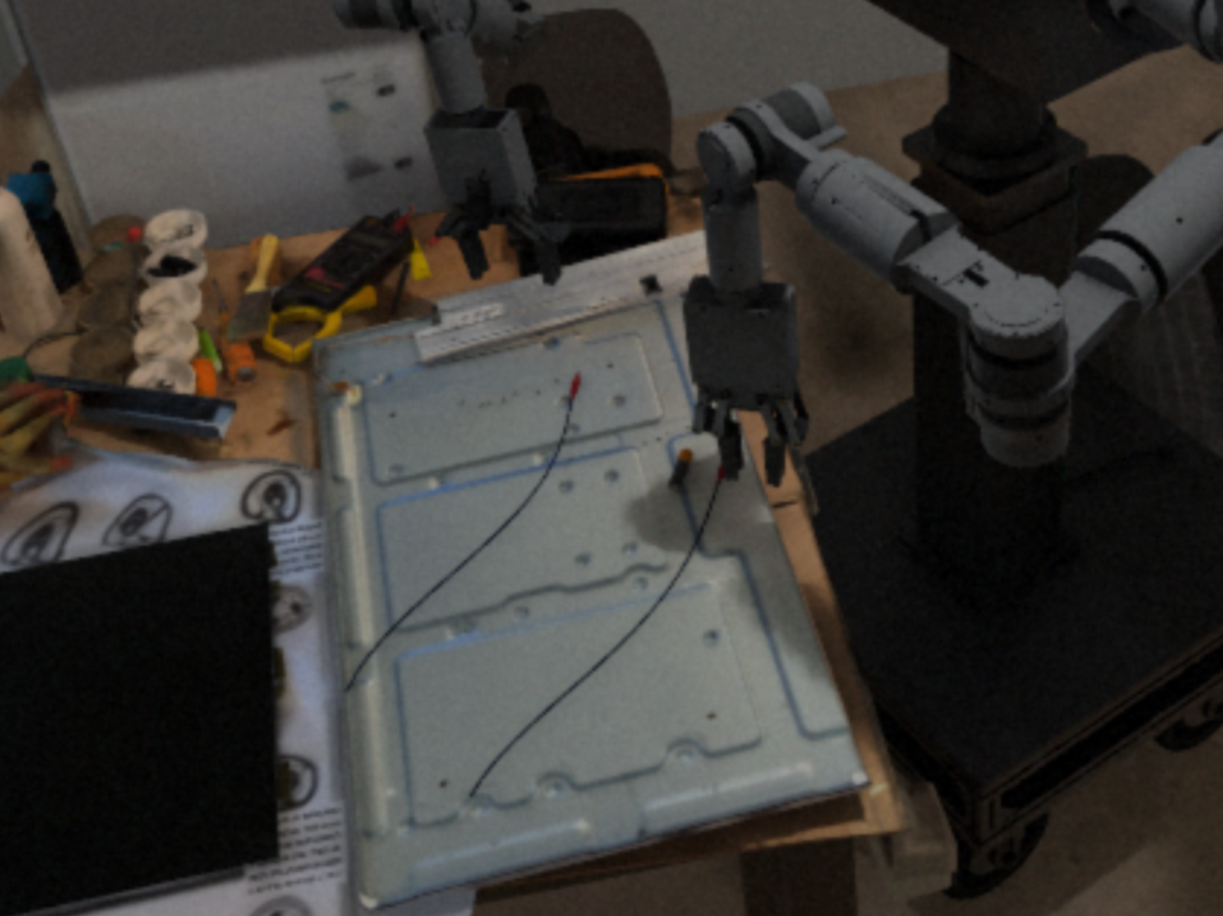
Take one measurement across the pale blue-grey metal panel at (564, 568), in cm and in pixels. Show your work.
Physical size ≈ 42.9 cm
Opposite edges: (336, 627), (773, 516)
Size in pixels = √((773 − 336)² + (627 − 516)²) = 451 px
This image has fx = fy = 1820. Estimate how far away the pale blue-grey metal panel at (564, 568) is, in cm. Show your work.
Distance = focal length × physical size / size in pixels = 1820 × 42.9 / 451 = 173.1 cm
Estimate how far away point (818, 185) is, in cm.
139.9
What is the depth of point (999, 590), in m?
2.316
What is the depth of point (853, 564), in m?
2.390
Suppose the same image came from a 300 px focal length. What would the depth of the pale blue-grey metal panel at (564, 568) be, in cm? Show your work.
Distance = focal length × physical size / size in pixels = 300 × 42.9 / 451 = 28.5 cm
